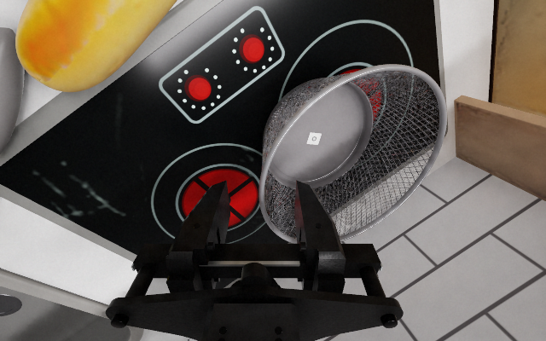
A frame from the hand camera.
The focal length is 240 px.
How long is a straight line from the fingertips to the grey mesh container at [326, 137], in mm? 81 mm
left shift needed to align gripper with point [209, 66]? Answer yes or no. yes
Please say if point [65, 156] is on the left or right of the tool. left
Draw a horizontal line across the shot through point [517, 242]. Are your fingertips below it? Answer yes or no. no
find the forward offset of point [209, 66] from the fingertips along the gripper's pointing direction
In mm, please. 39 mm
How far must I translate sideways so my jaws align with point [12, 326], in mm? left: 270 mm
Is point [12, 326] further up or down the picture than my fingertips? down
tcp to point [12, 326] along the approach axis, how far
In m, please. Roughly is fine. 0.02 m
